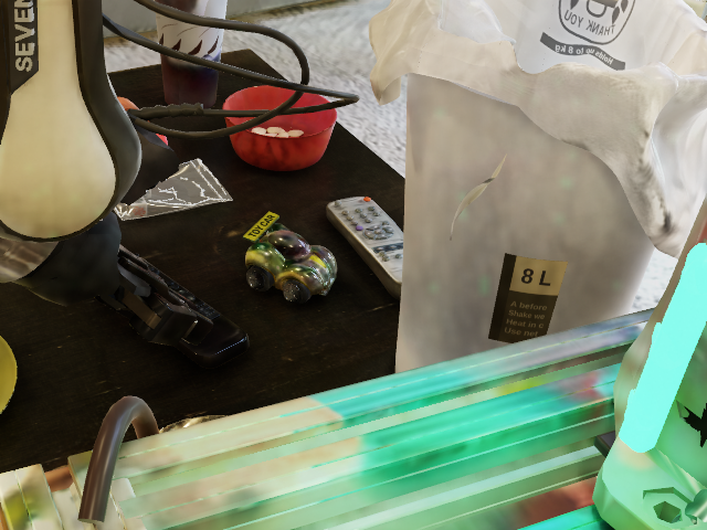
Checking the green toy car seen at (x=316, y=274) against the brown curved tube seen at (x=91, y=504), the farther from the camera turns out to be the green toy car.
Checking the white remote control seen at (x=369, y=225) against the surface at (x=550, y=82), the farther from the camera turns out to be the white remote control seen at (x=369, y=225).
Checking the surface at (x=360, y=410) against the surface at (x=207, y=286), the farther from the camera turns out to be the surface at (x=207, y=286).
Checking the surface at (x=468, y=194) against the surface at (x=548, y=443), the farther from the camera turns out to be the surface at (x=468, y=194).
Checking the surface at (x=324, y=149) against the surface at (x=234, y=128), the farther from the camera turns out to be the surface at (x=324, y=149).
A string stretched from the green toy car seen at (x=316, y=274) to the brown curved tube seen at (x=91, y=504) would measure 67.4 cm.
